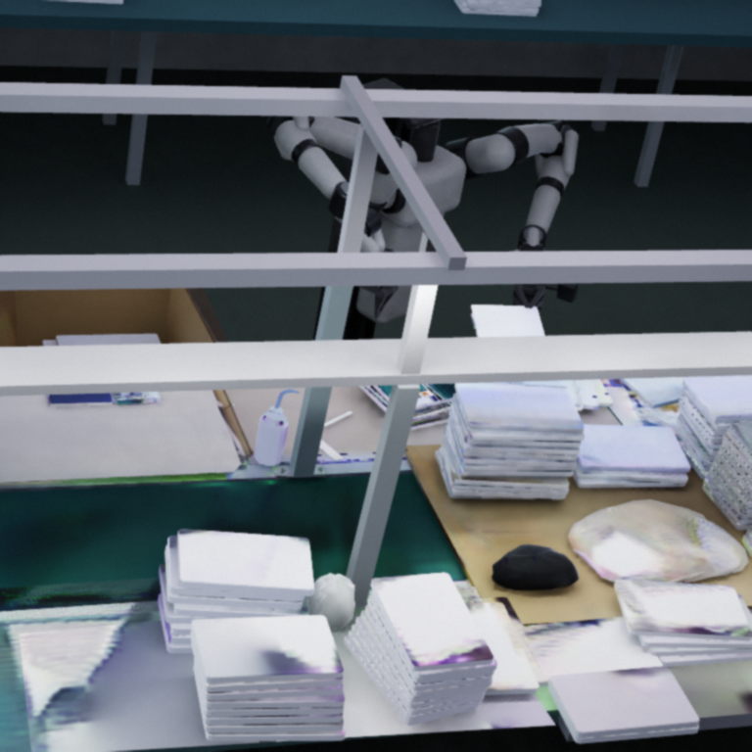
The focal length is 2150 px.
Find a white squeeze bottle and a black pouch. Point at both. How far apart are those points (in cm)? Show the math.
White squeeze bottle: at (267, 430), depth ≈ 439.6 cm
Black pouch: at (550, 569), depth ≈ 420.2 cm
Offset in the image plane ≈ 62.2 cm
Depth offset = 439.6 - 420.2 = 19.4 cm
Straight-line distance = sqrt(offset in the image plane^2 + depth offset^2) = sqrt(62.2^2 + 19.4^2) = 65.2 cm
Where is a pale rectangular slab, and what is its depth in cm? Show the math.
Pixel: (488, 397)
Edge pixels: (461, 405), (576, 409)
Size in the image = sqrt((576 - 461)^2 + (409 - 405)^2) = 115 px
Real size ≈ 24.7 cm
Depth = focal length * real size / size in the image = 2150 * 24.7 / 115 = 461.8 cm
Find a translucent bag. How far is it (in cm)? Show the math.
Pixel: (600, 535)
Edge pixels: (569, 540), (737, 540)
Size in the image = 737 - 569 = 168 px
Real size ≈ 36.3 cm
Depth = focal length * real size / size in the image = 2150 * 36.3 / 168 = 464.6 cm
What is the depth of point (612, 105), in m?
4.29
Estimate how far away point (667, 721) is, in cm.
393.0
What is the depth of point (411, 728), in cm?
384.4
